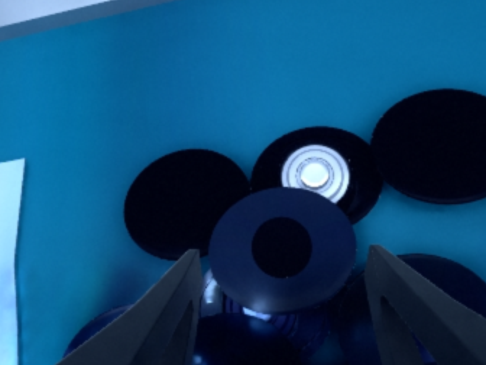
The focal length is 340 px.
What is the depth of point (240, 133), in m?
0.233
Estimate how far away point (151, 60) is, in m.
0.264
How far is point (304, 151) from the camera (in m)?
0.213
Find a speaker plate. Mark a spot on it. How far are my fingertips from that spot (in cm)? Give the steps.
Where the fingertips would meet: pixel (282, 262), depth ≈ 10.9 cm
Speaker plate: pixel (285, 271), depth ≈ 18.3 cm
Forward = object depth - fingertip depth = 18.3 - 10.9 = 7.4 cm
Right of the fingertips ≈ 0.6 cm
Down from the fingertips ≈ 2.6 cm
Total distance = sqrt(forward^2 + right^2 + down^2) = sqrt(7.4^2 + 0.6^2 + 2.6^2) = 7.9 cm
